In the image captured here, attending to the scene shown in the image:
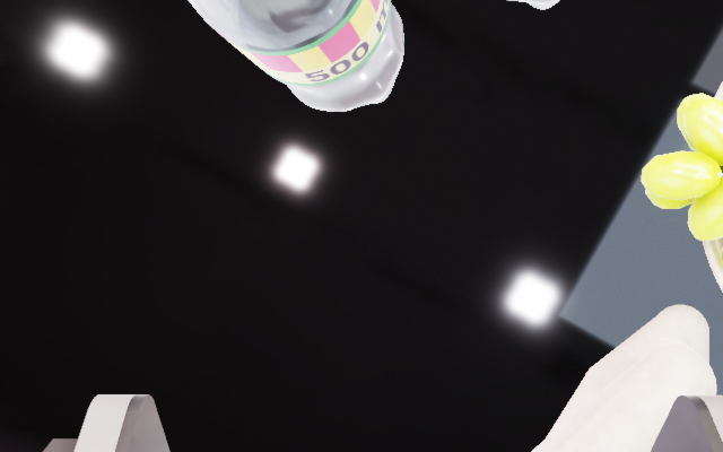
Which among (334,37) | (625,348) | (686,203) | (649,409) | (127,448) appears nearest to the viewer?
(127,448)

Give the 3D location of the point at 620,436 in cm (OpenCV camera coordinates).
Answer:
(6.9, 5.6, 19.4)

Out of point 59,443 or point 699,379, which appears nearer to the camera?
point 59,443

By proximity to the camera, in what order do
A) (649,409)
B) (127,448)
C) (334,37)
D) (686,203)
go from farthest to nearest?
1. (686,203)
2. (334,37)
3. (649,409)
4. (127,448)

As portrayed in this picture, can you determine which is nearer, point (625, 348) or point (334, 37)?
point (334, 37)

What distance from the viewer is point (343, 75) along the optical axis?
28.9 centimetres

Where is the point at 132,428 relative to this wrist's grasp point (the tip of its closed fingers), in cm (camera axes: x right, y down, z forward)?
(-3.6, -0.3, -1.4)

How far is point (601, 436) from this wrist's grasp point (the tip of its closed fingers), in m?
0.109

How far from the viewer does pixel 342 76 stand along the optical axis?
0.951 ft

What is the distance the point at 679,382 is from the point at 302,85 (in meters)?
0.175

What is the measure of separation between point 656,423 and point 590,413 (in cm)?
1.8

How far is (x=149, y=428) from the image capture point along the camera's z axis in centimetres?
9.9

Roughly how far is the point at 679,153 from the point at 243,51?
0.558 ft

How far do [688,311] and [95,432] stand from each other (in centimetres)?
29.0

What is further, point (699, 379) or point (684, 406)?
point (699, 379)

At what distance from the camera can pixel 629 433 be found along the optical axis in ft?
0.637

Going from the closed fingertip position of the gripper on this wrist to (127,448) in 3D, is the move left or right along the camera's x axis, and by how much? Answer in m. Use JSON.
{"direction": "left", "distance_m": 0.036}

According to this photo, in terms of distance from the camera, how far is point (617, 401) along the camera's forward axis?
0.202 m

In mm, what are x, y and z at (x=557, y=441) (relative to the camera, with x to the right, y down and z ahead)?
(55, 61, 207)

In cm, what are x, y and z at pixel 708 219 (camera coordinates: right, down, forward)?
(13.5, -0.2, 28.5)

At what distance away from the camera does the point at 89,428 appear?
0.093m

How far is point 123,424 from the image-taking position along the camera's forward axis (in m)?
0.093

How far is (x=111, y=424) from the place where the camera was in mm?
93

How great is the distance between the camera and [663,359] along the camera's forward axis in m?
0.205

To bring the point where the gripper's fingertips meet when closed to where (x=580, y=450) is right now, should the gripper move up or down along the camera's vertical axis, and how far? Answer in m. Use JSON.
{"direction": "down", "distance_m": 0.031}

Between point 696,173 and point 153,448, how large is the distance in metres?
0.239

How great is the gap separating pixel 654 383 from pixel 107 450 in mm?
158
